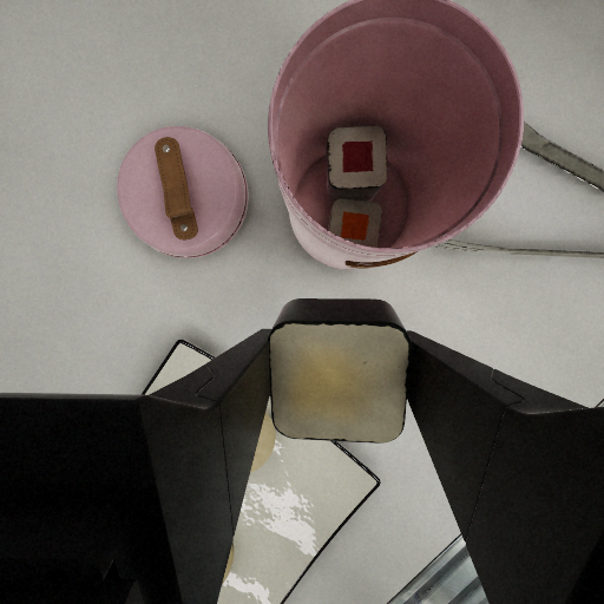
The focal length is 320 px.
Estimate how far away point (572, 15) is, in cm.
26.7
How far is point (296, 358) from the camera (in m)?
0.094
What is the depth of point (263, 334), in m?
0.100
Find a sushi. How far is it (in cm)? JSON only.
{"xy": [317, 374], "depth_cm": 9.5}
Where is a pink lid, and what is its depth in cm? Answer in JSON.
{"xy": [163, 171], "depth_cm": 26.0}
